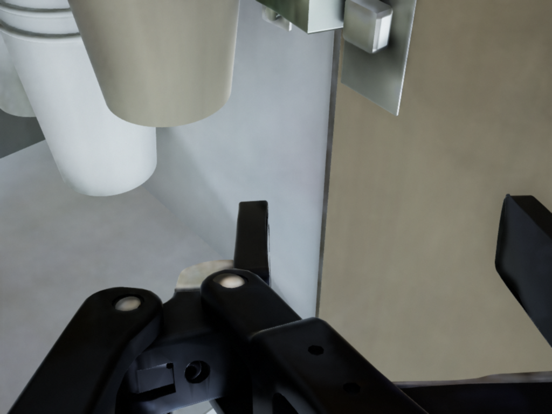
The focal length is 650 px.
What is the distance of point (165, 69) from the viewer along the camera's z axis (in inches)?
8.91

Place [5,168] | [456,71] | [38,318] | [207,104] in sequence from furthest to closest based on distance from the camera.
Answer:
[5,168] → [38,318] → [207,104] → [456,71]

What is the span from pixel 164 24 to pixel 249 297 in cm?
12.9

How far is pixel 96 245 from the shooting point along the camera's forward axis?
1.464ft

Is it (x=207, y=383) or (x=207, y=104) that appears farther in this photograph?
(x=207, y=104)

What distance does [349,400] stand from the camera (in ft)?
0.272

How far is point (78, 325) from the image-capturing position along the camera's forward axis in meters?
0.107

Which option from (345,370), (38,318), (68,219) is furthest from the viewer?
(68,219)

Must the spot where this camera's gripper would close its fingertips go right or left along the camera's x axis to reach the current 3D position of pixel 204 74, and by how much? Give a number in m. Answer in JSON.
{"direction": "left", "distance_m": 0.053}

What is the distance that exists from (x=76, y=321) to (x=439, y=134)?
151 mm

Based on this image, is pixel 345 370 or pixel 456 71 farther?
pixel 456 71

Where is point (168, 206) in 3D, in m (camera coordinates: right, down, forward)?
(-0.078, 0.000, 0.471)

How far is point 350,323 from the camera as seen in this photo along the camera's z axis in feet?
1.077

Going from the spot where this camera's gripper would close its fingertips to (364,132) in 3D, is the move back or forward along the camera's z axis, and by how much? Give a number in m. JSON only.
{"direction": "forward", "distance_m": 0.084}

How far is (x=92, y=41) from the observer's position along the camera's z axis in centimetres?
22.6

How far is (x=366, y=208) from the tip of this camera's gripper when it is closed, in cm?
10.5

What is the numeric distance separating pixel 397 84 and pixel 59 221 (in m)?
0.312

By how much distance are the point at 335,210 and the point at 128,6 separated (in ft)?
0.434

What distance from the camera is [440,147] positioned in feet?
0.736

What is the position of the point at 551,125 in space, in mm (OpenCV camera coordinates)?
(79, -23, 185)

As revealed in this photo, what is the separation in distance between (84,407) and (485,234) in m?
0.169

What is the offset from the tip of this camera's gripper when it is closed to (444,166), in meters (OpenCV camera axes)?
(0.032, -0.019, 0.056)

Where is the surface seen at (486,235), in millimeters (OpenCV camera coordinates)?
(73, 10, 225)

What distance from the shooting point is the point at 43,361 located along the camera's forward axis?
0.099 m

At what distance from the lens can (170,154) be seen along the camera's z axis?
0.427 metres

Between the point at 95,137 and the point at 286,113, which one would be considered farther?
the point at 95,137

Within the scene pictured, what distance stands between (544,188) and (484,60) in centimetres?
4.3
